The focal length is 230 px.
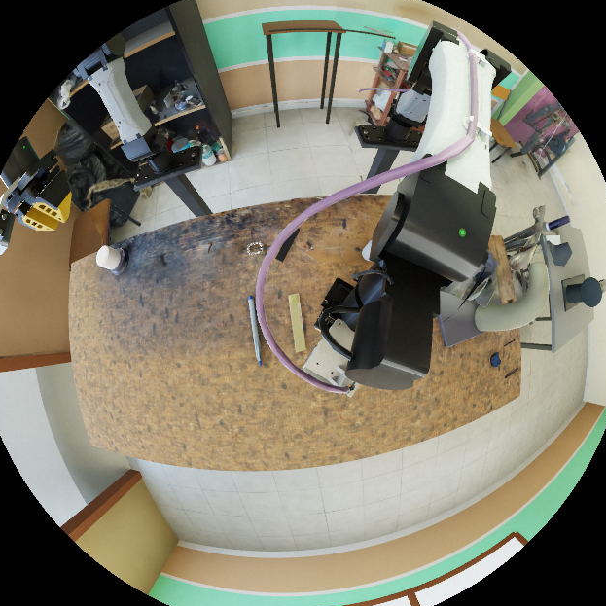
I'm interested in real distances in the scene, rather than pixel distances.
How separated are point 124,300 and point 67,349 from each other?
4.230ft

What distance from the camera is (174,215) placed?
4.392 ft

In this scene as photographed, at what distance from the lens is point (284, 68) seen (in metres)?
1.00

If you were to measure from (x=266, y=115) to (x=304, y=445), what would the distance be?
2136 mm

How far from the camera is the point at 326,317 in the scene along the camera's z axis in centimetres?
20.3

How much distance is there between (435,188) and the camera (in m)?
0.11

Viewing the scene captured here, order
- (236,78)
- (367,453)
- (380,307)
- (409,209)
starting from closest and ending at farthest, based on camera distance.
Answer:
(409,209) < (380,307) < (367,453) < (236,78)

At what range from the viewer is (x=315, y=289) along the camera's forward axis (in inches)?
16.39

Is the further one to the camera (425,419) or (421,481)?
(421,481)

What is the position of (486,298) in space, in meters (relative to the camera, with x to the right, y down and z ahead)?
(0.365, -0.011, 0.346)

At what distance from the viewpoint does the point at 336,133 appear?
4.588 ft

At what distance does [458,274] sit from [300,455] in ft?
1.38

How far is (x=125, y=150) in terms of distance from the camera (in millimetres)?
305

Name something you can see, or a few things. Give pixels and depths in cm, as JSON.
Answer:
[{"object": "black sack", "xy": [92, 167], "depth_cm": 86.9}, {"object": "pale yellow-green strip", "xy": [297, 334], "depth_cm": 40.3}]

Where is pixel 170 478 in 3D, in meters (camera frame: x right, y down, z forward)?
(-1.048, 1.386, 1.191)

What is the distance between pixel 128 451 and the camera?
0.37 m

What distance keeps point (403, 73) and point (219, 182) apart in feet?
4.79

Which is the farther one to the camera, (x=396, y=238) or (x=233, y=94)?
(x=233, y=94)
